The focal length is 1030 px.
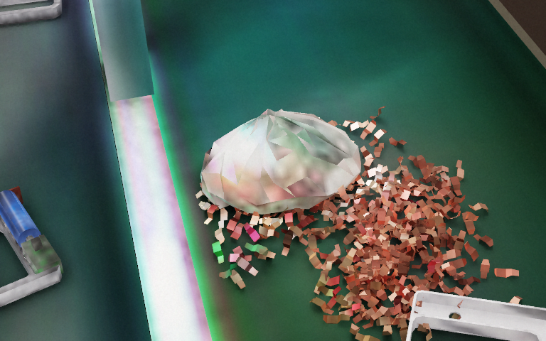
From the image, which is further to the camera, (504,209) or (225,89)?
(225,89)

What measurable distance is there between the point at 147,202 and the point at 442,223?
0.720 feet

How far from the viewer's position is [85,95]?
2.953ft

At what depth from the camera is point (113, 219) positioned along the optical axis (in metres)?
0.767

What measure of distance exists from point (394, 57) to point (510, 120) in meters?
0.133

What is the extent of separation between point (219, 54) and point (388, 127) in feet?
0.620

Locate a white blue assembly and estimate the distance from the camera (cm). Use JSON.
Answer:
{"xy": [35, 258], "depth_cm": 71.4}

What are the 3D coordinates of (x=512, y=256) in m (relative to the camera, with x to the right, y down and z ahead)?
(0.164, 0.059, 0.708)

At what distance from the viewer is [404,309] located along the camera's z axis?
26.15 inches

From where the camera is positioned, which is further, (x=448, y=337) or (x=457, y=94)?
(x=457, y=94)

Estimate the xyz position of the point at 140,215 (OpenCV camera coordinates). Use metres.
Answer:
(-0.098, 0.033, 0.763)

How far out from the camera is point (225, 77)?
0.905 m

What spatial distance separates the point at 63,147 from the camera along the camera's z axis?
0.841 meters

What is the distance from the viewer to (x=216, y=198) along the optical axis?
2.472 feet

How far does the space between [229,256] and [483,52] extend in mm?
336

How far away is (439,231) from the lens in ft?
2.368

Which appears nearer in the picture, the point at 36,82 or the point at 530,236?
the point at 530,236

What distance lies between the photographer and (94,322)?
2.243ft
